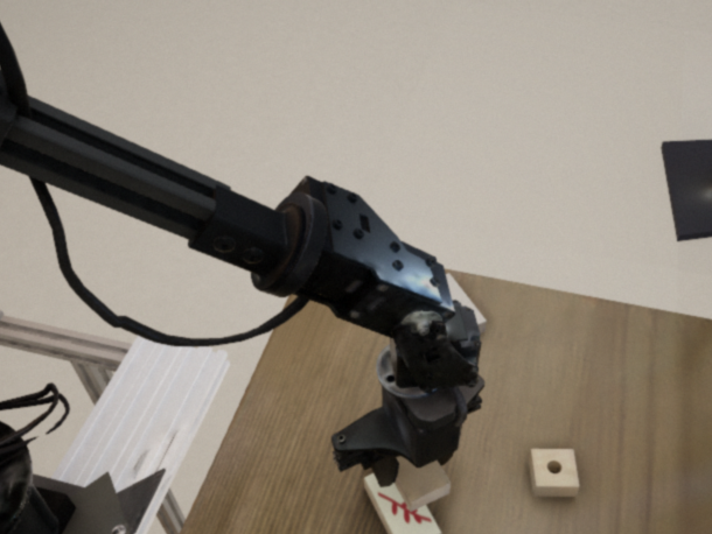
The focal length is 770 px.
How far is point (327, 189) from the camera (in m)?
0.353
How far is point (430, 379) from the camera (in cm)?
39.4
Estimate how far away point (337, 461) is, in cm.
45.7
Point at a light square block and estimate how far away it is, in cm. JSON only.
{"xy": [566, 475], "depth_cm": 52.6}
